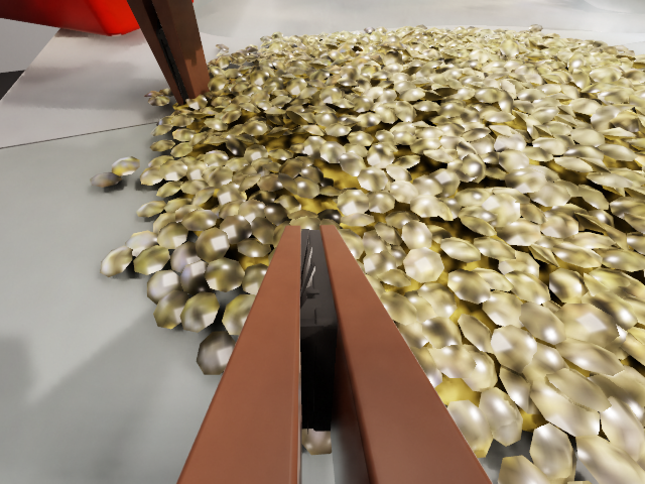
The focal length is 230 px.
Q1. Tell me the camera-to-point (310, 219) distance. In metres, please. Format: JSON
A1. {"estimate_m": 0.087}

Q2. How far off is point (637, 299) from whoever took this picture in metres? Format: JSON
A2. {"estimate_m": 0.083}

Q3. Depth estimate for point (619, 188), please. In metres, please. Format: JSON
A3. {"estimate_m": 0.099}

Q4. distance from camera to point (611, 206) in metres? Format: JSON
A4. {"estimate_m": 0.102}

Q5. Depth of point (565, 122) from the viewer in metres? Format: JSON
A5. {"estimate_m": 0.122}

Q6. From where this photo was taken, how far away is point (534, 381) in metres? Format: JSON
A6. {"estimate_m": 0.070}

